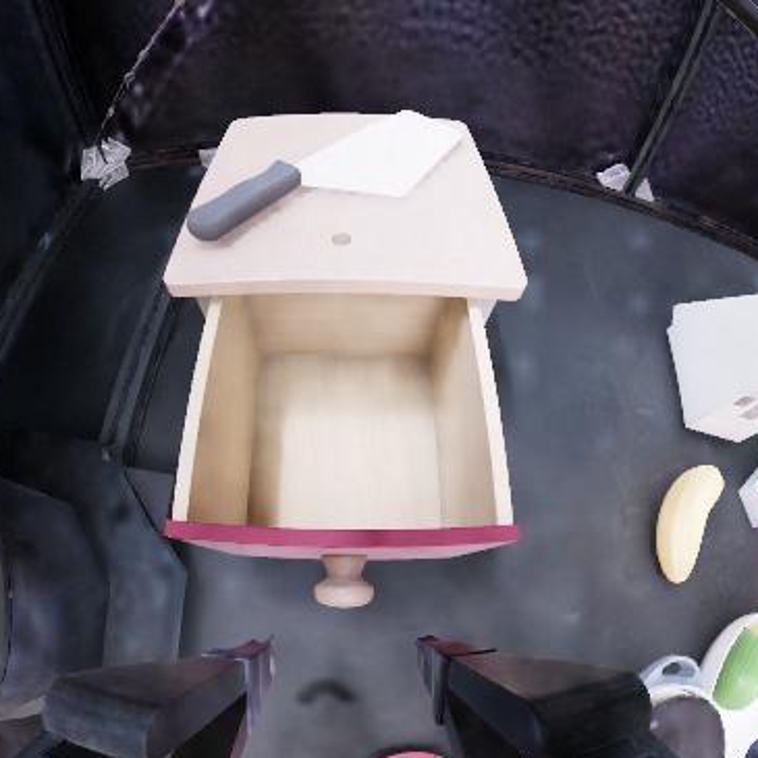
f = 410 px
Operator: how much to move the arm left or right and up or down so it lines up with the yellow banana
Robot: 203 mm right, 9 mm up
Operator: lateral/vertical alignment correction for the surface at (424, 225)
Robot: 34 mm right, 156 mm up
Operator: Give the horizontal offset in the image from the fingertips to the surface at (601, 619).
Robot: 151 mm right
Operator: distance from camera to the yellow banana?
Robot: 181 mm
Operator: Project the fingertip-to-surface at (601, 619) vector onto the approach axis: how long is it?
Robot: 78 mm
